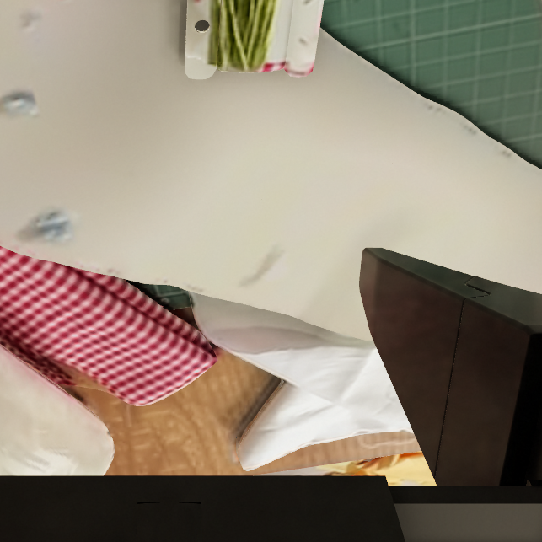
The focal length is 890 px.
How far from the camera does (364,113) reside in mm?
292

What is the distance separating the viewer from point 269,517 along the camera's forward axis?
0.097 metres

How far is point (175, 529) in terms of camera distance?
0.094 m

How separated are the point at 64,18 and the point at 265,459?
25.9 cm

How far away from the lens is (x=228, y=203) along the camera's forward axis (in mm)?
313

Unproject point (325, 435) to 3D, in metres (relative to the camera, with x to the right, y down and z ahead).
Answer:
(0.025, 0.076, 0.431)

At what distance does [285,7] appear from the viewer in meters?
0.249

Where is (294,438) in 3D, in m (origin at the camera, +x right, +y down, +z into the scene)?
(0.010, 0.078, 0.430)

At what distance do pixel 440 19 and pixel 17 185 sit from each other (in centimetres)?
14.5

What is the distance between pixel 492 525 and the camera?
0.119 m

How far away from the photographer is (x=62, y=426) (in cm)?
34.8

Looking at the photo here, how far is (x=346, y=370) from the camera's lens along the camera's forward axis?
393mm

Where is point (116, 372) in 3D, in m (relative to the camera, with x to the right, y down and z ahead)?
(-0.065, 0.043, 0.378)

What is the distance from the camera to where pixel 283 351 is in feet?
1.244

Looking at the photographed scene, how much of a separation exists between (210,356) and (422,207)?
0.360 feet
